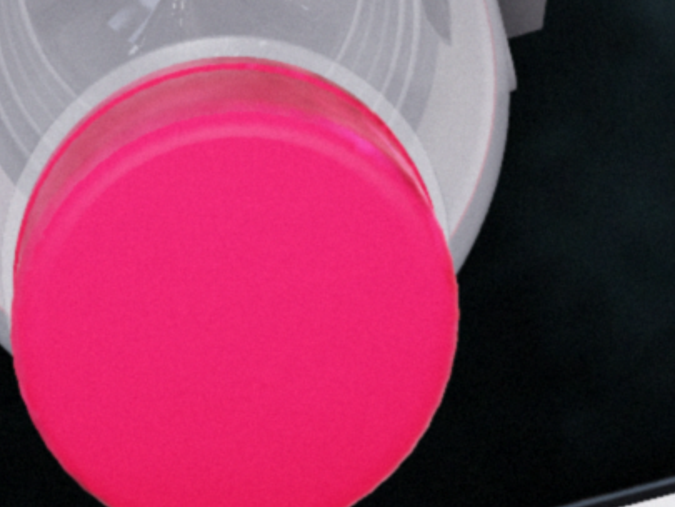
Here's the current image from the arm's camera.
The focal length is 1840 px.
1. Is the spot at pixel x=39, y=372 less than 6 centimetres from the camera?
no
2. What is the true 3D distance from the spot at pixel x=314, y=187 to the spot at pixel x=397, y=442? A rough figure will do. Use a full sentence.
The straight-line distance between the spot at pixel x=314, y=187 and the spot at pixel x=397, y=442 is 2 centimetres.
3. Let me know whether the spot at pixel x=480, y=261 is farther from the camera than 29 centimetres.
yes
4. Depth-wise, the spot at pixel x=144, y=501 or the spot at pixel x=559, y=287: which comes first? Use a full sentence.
Of the spot at pixel x=144, y=501 and the spot at pixel x=559, y=287, the lower depth value goes to the spot at pixel x=144, y=501.
